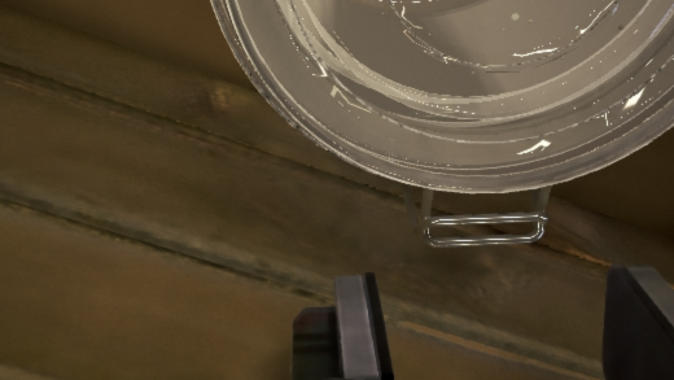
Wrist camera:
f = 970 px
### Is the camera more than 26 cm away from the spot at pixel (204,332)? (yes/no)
no

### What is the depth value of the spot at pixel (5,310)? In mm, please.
It's roughly 160 mm from the lens.

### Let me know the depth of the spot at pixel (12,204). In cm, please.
Maybe 18.5 cm.

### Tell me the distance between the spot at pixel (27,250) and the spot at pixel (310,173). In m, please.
Roughly 0.091 m.

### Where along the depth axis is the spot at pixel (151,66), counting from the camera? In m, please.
About 0.258 m from the camera.

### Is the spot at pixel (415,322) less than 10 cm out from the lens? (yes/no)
no

